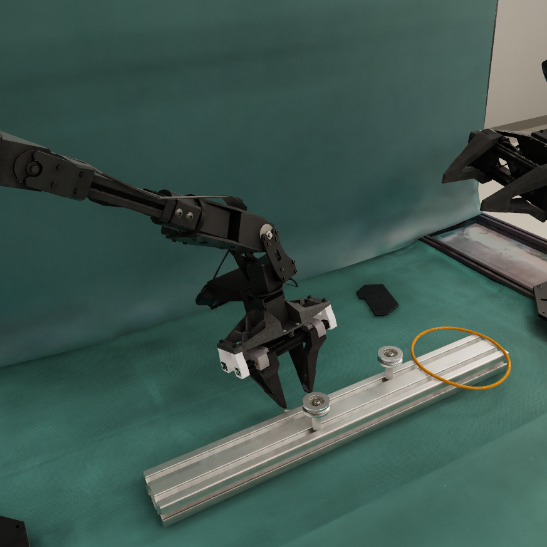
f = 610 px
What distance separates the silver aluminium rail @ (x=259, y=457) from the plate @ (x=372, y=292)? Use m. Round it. 0.44
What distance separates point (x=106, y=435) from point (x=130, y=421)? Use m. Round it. 0.03
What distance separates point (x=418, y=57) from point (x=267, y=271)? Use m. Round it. 0.58
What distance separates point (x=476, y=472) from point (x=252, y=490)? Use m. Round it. 0.25
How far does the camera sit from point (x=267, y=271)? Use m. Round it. 0.71
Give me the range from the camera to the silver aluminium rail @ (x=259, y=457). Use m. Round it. 0.68
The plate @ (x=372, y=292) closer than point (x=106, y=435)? No
